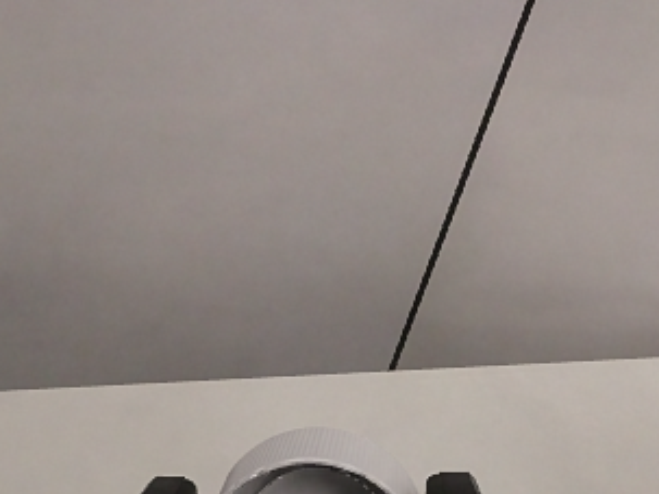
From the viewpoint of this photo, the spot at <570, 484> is 23.4 inches away.
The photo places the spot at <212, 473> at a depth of 20.8 inches.
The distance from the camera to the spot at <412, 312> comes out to 29.6 inches.
